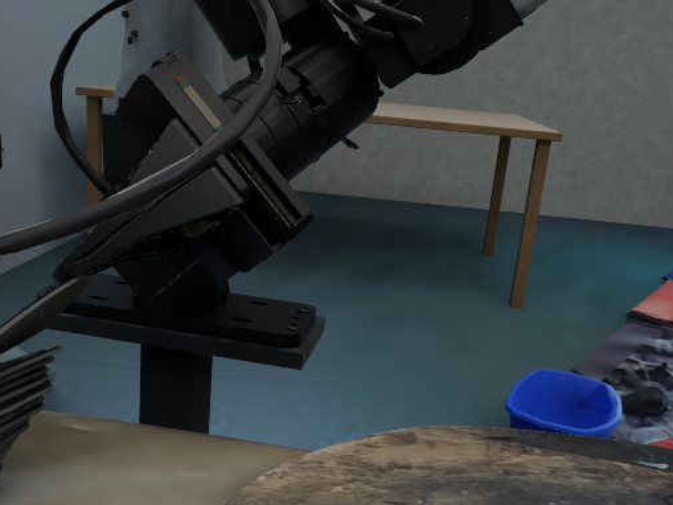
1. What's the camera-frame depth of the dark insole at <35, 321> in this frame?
0.309 m
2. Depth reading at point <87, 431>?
0.377 m
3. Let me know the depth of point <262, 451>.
0.374 m
